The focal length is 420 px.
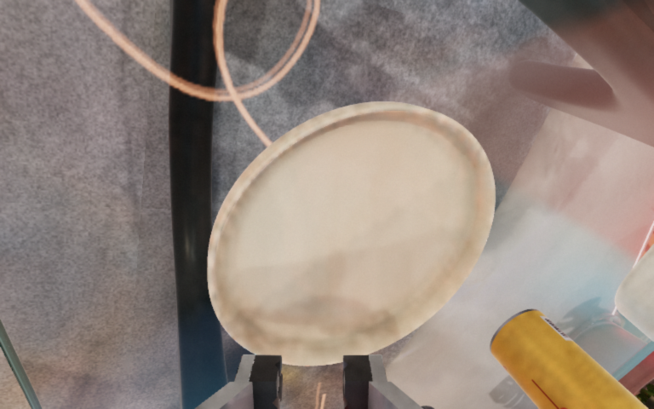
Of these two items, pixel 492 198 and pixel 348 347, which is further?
pixel 348 347

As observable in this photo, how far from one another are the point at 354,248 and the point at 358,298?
4.8cm

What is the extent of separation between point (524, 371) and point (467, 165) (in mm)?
218

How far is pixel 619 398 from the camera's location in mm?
326

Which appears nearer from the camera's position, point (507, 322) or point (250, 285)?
point (250, 285)

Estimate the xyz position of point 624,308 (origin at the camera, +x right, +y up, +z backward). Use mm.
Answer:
(317, -111, -445)

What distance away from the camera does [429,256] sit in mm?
315

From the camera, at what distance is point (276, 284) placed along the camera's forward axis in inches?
10.85

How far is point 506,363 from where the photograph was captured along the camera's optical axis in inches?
15.63

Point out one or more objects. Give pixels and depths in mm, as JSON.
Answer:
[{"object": "cream plate", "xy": [343, 273], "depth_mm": 292}]

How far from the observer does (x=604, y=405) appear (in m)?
0.324

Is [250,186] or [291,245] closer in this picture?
[250,186]

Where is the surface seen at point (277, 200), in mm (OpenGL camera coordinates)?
(-29, 2, -245)

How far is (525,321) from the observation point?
396mm

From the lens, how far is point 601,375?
345 millimetres

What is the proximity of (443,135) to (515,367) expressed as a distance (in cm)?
25.1

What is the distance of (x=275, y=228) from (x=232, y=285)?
4.7cm

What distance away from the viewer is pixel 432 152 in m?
0.268
